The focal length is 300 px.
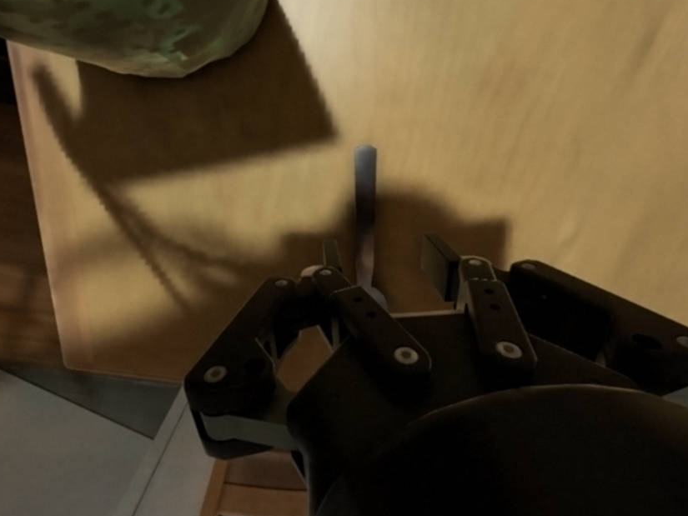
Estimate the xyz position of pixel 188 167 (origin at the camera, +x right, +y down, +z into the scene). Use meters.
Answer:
(-0.096, -0.055, 0.176)

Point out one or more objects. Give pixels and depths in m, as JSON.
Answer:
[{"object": "spoon", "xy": [364, 241], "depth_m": 0.195}]

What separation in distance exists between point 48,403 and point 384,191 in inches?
62.56

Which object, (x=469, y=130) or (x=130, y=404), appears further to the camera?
(x=130, y=404)

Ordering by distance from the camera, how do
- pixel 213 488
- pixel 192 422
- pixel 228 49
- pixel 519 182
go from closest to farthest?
pixel 228 49 < pixel 519 182 < pixel 213 488 < pixel 192 422

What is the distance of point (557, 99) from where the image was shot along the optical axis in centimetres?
18.1

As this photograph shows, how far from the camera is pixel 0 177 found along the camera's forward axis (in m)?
0.81

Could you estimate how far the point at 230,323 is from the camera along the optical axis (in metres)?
0.10

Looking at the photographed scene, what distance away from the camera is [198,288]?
0.21m

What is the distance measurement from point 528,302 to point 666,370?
46 mm

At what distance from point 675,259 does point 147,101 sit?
0.36 metres

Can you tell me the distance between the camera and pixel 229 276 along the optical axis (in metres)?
0.21

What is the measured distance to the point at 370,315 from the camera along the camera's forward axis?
93 millimetres

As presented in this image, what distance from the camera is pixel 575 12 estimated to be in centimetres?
16.5

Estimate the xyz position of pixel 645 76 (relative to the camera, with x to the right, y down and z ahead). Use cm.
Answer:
(16.6, -10.2, 18.0)

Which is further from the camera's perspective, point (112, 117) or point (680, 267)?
point (680, 267)

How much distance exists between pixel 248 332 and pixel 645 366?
0.11 metres

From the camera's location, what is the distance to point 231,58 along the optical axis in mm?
157
